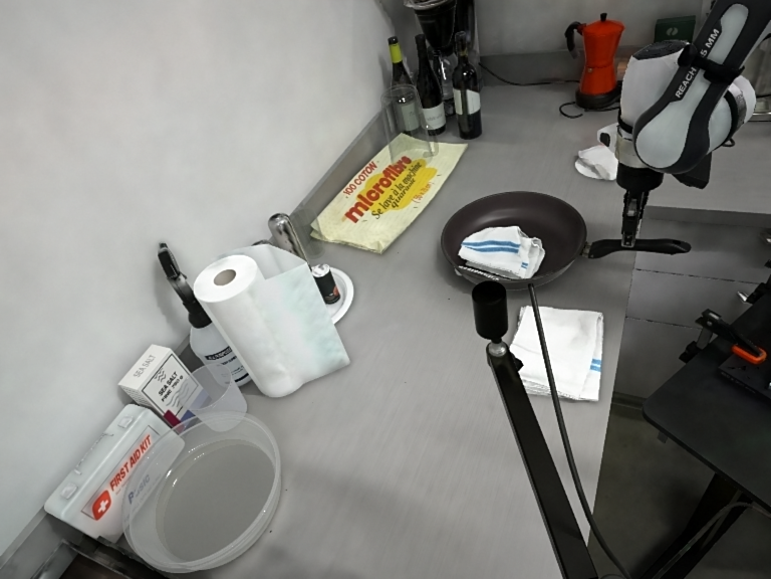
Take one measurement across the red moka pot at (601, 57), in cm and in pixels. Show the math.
True size ~ 19.5 cm
Opposite edges: (591, 22), (611, 89)
Size in pixels = sqrt((611 - 591)**2 + (89 - 22)**2) = 70 px
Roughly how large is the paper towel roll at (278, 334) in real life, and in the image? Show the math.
True size ~ 29.6 cm
Opposite edges: (235, 249), (303, 383)
Size in pixels = sqrt((303 - 235)**2 + (383 - 249)**2) = 150 px
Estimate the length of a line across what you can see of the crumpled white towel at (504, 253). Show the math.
True size ~ 18.6 cm
Opposite edges: (460, 256), (544, 251)
Size in pixels = sqrt((544 - 460)**2 + (256 - 251)**2) = 84 px
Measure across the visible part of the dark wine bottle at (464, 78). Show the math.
True size ~ 30.4 cm
Opposite edges: (459, 32), (471, 139)
Size in pixels = sqrt((471 - 459)**2 + (139 - 32)**2) = 108 px
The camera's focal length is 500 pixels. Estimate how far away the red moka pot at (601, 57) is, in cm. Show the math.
Depth = focal length * true size / size in pixels = 500 * 19.5 / 70 = 139.3 cm
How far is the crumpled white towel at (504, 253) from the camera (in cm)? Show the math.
Depth = focal length * true size / size in pixels = 500 * 18.6 / 84 = 110.7 cm
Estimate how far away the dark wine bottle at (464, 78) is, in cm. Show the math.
Depth = focal length * true size / size in pixels = 500 * 30.4 / 108 = 140.7 cm
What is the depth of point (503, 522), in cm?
73.6
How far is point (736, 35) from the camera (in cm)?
55.7
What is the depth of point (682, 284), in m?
1.304
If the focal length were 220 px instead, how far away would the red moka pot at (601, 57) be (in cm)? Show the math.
Depth = focal length * true size / size in pixels = 220 * 19.5 / 70 = 61.3 cm
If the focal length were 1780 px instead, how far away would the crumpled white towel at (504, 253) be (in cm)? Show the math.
Depth = focal length * true size / size in pixels = 1780 * 18.6 / 84 = 394.1 cm
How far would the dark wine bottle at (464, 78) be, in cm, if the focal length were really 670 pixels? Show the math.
Depth = focal length * true size / size in pixels = 670 * 30.4 / 108 = 188.6 cm
